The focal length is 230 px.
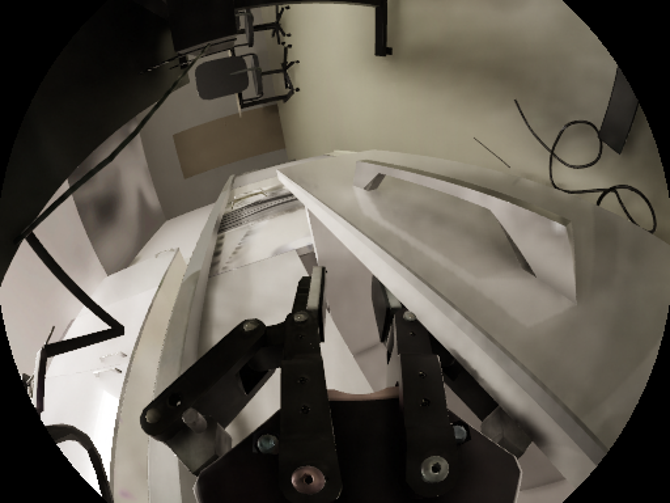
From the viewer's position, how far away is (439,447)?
0.034 metres

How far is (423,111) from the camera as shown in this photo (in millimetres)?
827

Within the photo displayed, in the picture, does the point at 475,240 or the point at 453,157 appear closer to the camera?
the point at 475,240

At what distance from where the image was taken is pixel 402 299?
8.9cm

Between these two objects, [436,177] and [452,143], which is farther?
[452,143]

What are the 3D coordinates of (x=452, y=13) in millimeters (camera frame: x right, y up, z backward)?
(407, 825, -429)

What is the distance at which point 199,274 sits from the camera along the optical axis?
1.213 ft

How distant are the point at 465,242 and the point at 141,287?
148.0 centimetres

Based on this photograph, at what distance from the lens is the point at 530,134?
44.4 cm

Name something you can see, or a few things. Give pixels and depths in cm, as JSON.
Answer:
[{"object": "white panel", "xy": [282, 232], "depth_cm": 53.6}, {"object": "grey striped rectangle", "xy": [249, 216], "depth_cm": 66.8}]

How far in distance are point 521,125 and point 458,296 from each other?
0.752 metres

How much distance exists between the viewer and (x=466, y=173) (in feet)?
0.624

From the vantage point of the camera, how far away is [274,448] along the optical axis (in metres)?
0.041

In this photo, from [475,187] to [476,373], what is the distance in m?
0.070

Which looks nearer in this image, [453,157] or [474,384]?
[474,384]

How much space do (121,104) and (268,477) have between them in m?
0.453

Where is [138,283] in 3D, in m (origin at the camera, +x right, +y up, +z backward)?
(-1.184, -0.193, -1.044)

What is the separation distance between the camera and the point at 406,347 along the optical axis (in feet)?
0.229
